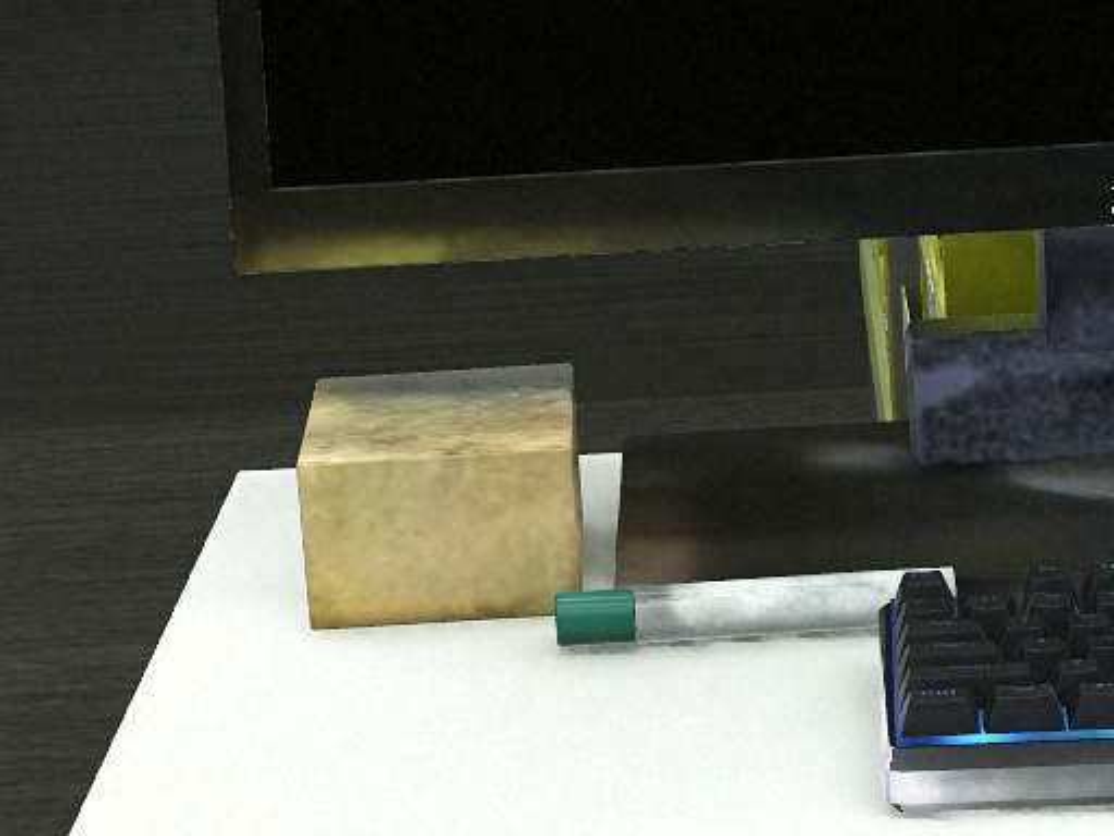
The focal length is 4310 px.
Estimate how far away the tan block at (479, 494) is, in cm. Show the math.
Real size ≈ 9.1 cm
Endpoints: (300, 505), (580, 488)
Apparent size = sqrt((580 - 300)^2 + (505 - 488)^2) = 281 px
Depth = focal length * real size / apparent size = 4310 * 9.1 / 281 = 139.6 cm
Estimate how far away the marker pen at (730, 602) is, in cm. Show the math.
Real size ≈ 1.7 cm
Endpoints: (729, 581), (733, 635)
Apparent size = sqrt((733 - 729)^2 + (635 - 581)^2) = 54 px
Depth = focal length * real size / apparent size = 4310 * 1.7 / 54 = 135.7 cm
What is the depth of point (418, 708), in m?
1.334
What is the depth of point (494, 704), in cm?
133.3
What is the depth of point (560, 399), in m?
1.456
